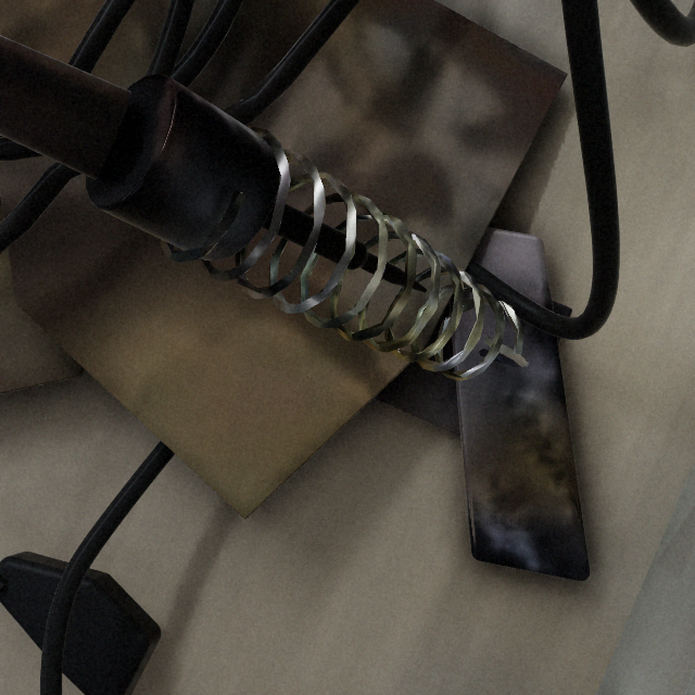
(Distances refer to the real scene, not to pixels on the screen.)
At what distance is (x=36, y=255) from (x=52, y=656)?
114mm

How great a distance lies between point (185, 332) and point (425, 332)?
2.77 inches

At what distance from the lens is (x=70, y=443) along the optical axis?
0.29 meters

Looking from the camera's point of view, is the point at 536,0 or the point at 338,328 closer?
the point at 338,328

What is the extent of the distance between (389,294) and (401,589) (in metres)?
0.09

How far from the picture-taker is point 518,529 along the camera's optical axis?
0.26 meters

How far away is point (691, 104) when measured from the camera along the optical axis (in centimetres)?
28.0

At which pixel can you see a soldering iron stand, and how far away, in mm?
(488, 396), 268 mm

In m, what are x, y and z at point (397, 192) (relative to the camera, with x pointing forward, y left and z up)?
(0.270, -0.015, 0.047)

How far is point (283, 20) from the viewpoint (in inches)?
10.98

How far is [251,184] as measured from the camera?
165mm

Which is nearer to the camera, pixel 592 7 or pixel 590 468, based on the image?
pixel 592 7

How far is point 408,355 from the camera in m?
0.22

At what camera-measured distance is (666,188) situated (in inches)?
10.99

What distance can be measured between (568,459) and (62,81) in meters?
0.18

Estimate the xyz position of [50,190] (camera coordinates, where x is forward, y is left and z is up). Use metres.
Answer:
(0.243, 0.081, 0.043)

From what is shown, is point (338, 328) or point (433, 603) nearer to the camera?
point (338, 328)

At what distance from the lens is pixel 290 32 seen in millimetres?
278
